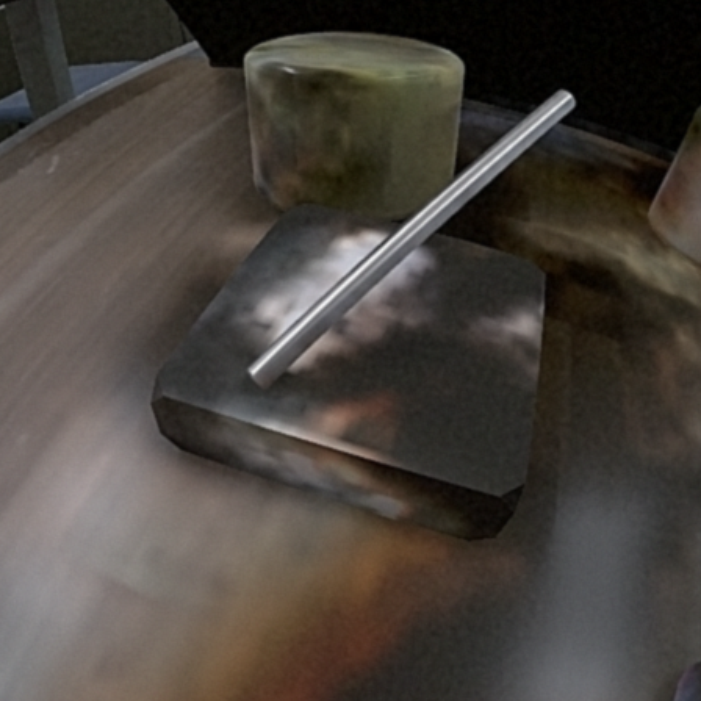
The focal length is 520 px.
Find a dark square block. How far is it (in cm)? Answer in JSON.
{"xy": [396, 354], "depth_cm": 9.9}
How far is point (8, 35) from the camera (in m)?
1.328
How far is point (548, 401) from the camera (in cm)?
11.7
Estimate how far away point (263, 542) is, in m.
0.094
